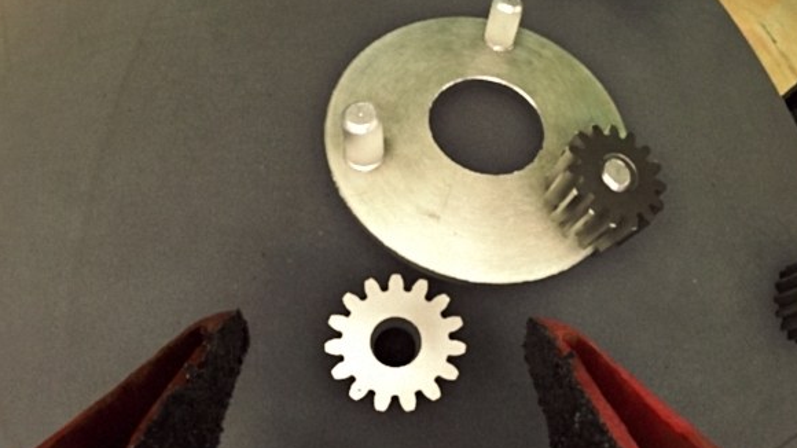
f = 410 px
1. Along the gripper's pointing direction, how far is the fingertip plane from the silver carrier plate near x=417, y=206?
2.8 inches
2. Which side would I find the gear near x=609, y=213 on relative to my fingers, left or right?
Right
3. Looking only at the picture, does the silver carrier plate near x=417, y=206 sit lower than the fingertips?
No
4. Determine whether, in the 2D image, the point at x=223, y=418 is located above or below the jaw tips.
Below
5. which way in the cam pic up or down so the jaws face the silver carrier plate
Up
